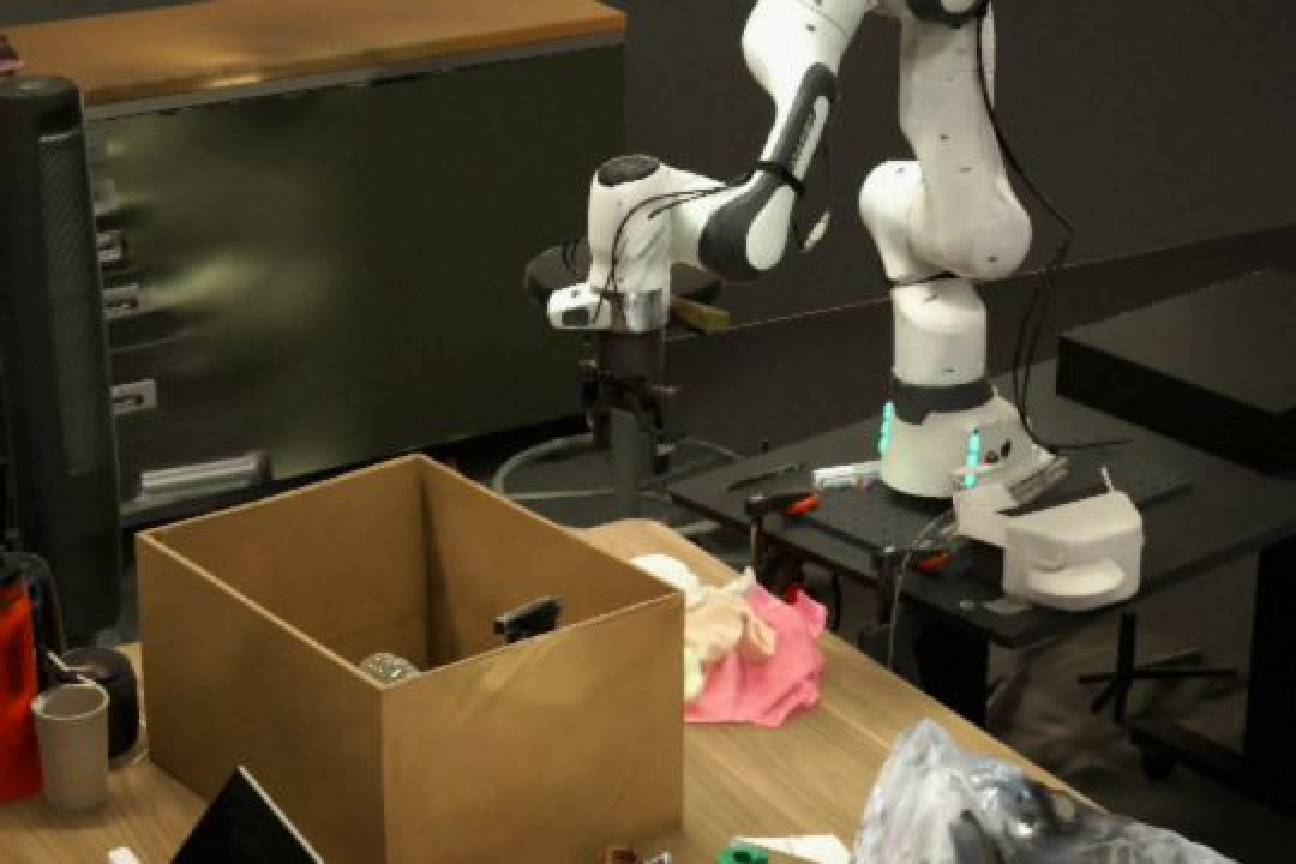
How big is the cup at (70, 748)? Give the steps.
True span ≈ 12.7 cm
Endpoints: (70, 684), (70, 808)
Span in the image = 808 − 684 = 124 px
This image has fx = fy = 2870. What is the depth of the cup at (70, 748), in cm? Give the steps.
Depth = focal length × true span ÷ span in the image = 2870 × 12.7 ÷ 124 = 293.9 cm
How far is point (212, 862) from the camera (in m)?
2.662
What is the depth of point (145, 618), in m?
2.962
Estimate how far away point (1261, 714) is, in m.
4.189
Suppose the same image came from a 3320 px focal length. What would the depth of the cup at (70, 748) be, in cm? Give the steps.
Depth = focal length × true span ÷ span in the image = 3320 × 12.7 ÷ 124 = 340.0 cm
